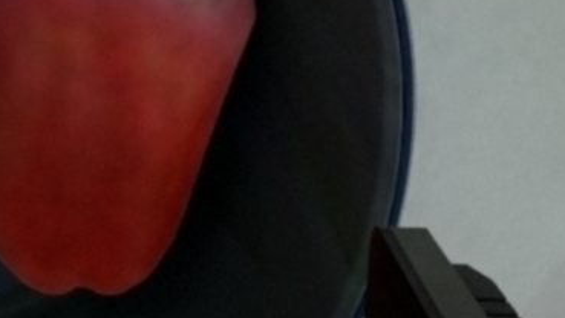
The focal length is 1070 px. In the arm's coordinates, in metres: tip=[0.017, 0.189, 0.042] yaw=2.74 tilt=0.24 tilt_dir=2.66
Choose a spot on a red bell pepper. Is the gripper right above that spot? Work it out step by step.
Red bell pepper: at (97, 66)
Going straight down, the gripper lands at: (70, 165)
Error right in the image ~ 0.005 m
Error up in the image ~ 0.019 m
Image right, in the arm's axes = (cos(yaw), sin(yaw)) = (cos(2.74), sin(2.74)) = (-0.920, 0.391)
Image up, in the arm's axes = (-sin(yaw), cos(yaw)) = (-0.391, -0.920)
Move = error right * image right + error up * image up = 0.005 * (-0.920, 0.391) + 0.019 * (-0.391, -0.920) = (-0.012, -0.016) m
New position = tip + move = (0.017, 0.189) + (-0.012, -0.016) = (0.005, 0.173) m
Distance to move = sqrt((-0.012)**2 + (-0.016)**2) = 0.02000 m
Lined up (within 0.02 m)? 0.02000 >= 0.02, so no
